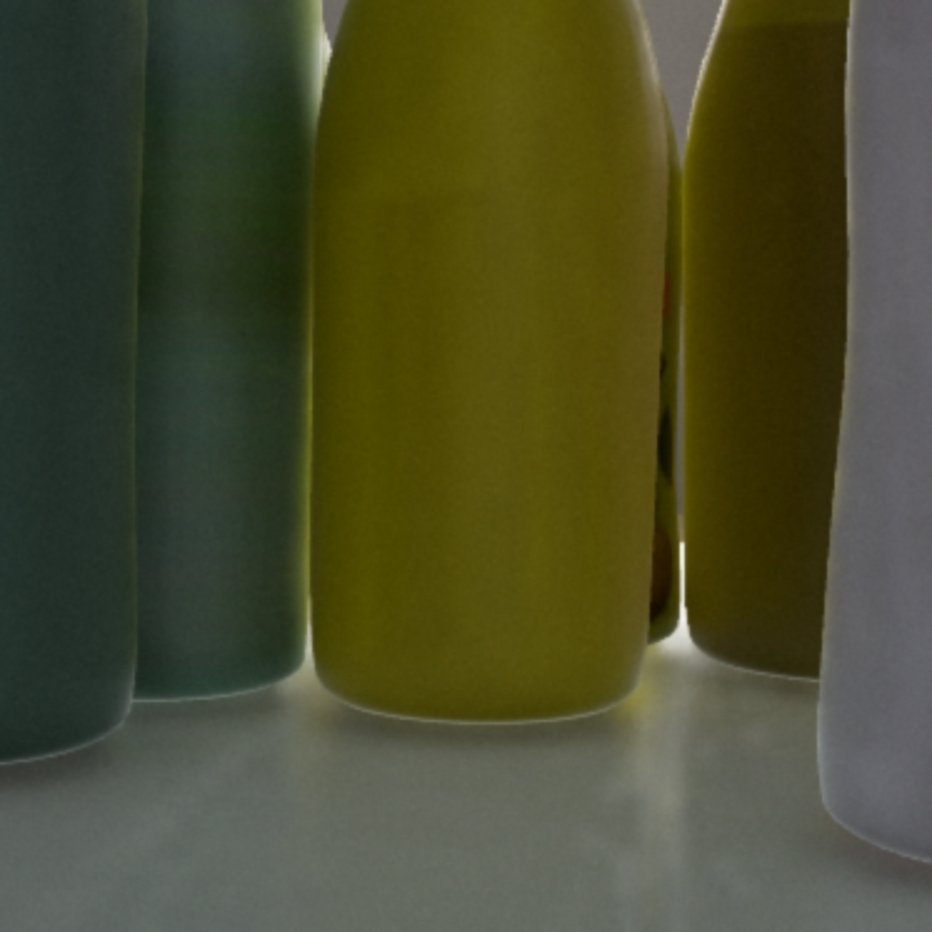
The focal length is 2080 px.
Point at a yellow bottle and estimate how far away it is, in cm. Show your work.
Pixel: (500, 246)
Opposite edges: (312, 299), (661, 302)
Span in the image = √((661 - 312)² + (302 - 299)²) = 349 px
True span ≈ 6.4 cm
Depth = focal length × true span / span in the image = 2080 × 6.4 / 349 = 38.1 cm
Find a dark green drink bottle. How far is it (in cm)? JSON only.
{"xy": [16, 151], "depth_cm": 32.0}
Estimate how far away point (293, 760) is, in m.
0.347
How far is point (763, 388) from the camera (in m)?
0.421
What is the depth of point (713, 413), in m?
0.432
